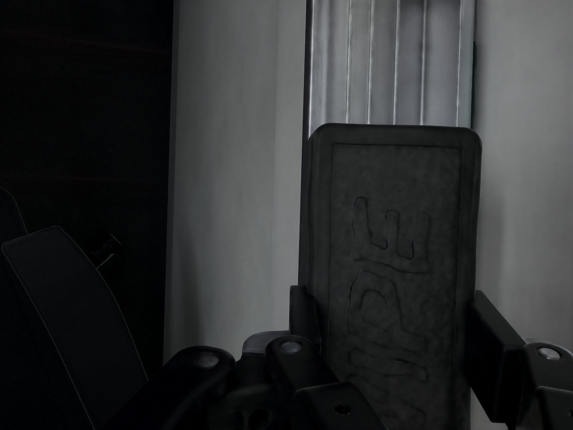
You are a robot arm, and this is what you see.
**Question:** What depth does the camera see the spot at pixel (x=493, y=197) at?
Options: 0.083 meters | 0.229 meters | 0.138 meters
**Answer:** 0.229 meters

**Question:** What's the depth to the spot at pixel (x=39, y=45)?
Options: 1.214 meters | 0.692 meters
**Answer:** 1.214 meters

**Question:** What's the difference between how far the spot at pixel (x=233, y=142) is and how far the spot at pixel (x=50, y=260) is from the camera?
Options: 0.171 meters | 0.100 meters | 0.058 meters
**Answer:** 0.100 meters

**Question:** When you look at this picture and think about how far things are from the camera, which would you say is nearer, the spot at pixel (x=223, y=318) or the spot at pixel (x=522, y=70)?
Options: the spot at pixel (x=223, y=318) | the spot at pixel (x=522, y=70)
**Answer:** the spot at pixel (x=522, y=70)

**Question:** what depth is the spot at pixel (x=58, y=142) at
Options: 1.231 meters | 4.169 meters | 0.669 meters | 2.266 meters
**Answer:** 1.231 meters

